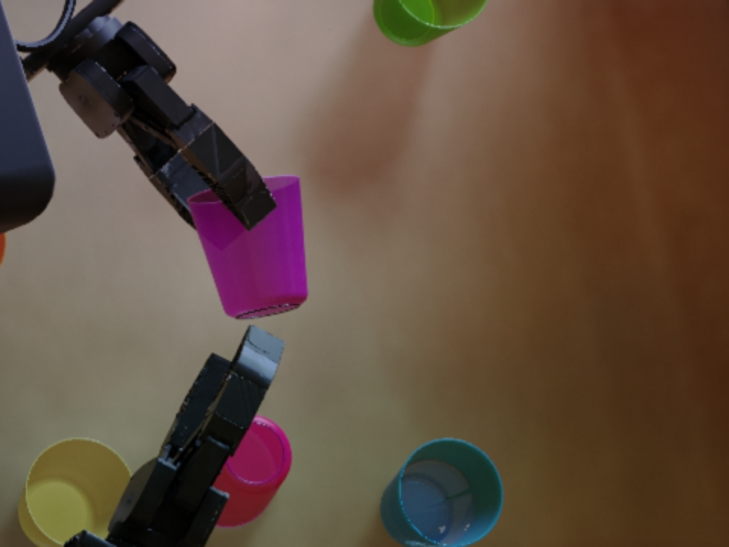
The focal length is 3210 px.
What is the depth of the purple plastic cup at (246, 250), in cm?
214.0
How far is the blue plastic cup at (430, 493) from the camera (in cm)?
240.8
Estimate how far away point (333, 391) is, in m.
2.360
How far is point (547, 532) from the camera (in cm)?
237.7
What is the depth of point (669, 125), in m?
2.482
